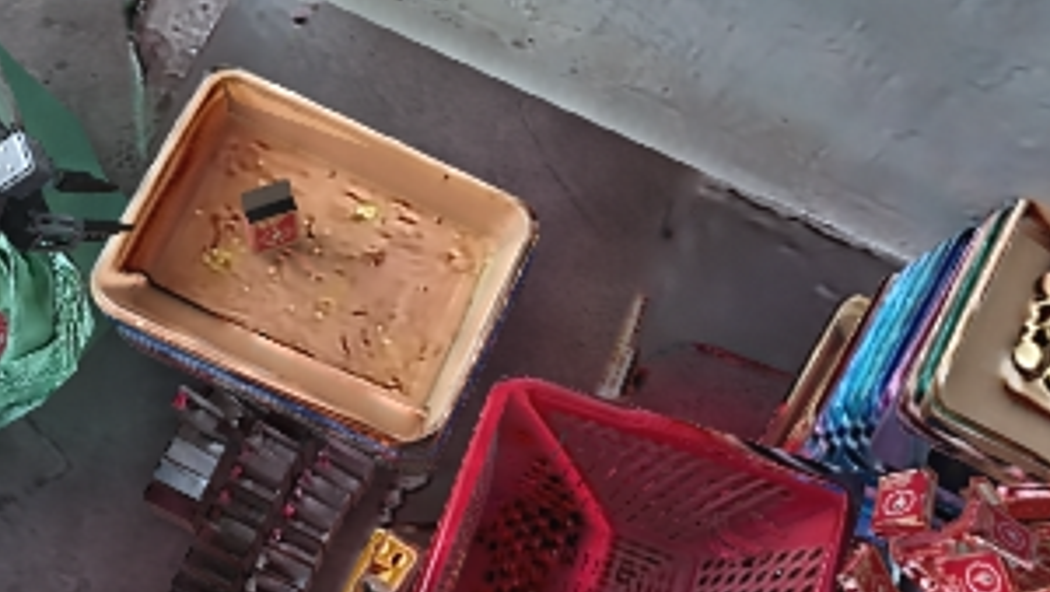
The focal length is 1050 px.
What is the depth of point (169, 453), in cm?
123.3
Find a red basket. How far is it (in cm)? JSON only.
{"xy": [502, 471], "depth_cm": 132.3}
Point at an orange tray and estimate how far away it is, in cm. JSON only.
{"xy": [355, 324], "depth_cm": 123.9}
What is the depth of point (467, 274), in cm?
128.5
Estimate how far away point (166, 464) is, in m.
1.222
